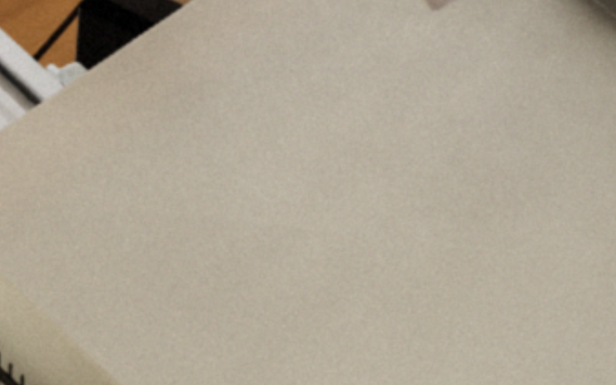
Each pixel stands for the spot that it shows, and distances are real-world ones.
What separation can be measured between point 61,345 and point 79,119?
0.128m

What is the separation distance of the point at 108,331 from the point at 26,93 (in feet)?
3.408

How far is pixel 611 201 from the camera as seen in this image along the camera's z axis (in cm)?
124.4

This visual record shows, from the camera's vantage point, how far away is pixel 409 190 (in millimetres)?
1235

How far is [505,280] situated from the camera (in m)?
1.208

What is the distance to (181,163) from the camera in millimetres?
1231

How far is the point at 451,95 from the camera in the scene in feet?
4.184

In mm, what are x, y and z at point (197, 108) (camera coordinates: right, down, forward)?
(-55, -42, 1253)

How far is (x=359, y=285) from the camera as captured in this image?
1.197 metres

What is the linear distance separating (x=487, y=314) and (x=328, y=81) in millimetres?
158

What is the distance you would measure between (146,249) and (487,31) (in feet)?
0.756

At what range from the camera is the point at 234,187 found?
1225 millimetres

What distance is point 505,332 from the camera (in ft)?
3.902

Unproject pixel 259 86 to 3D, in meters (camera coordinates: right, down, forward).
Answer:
(-0.025, -0.054, 1.266)

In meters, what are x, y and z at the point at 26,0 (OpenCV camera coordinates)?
(-0.396, -0.269, 3.494)

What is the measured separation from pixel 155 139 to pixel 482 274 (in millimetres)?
175

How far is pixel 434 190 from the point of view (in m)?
1.237
